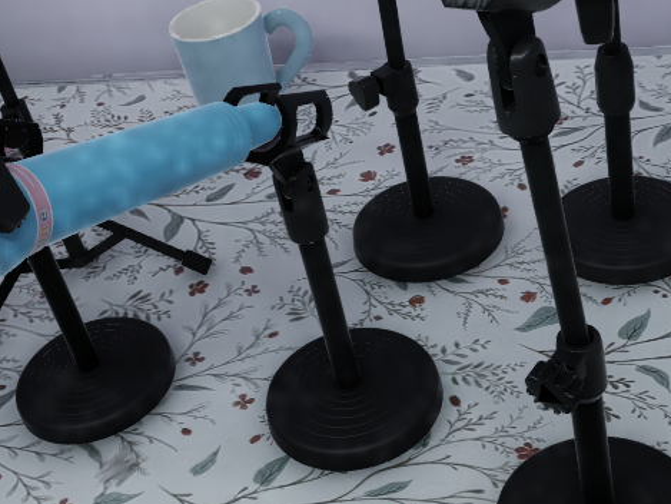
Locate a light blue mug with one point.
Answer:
(209, 29)

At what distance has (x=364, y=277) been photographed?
810mm

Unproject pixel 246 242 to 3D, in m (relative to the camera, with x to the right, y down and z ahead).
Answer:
(-0.071, -0.007, 0.873)

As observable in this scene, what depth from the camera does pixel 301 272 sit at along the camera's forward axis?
829 millimetres

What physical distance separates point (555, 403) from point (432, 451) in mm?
177

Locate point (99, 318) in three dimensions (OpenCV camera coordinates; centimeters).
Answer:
(-18.0, 5.1, 83.5)

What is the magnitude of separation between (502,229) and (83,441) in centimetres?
33.4

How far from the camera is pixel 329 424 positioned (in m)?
0.675

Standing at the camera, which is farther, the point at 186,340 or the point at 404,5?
the point at 404,5

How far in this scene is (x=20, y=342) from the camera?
2.725 ft

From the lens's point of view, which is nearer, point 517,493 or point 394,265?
point 517,493

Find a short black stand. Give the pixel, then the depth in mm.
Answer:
(53, 393), 749 mm

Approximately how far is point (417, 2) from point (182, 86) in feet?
0.833

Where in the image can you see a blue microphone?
(155, 163)

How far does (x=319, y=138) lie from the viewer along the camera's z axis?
57.6 centimetres

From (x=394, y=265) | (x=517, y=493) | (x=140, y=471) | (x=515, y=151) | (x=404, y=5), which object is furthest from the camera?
(x=404, y=5)

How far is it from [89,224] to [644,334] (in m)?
0.409

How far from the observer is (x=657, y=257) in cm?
73.9

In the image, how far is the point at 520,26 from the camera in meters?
0.411

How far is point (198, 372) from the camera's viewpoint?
0.764 meters
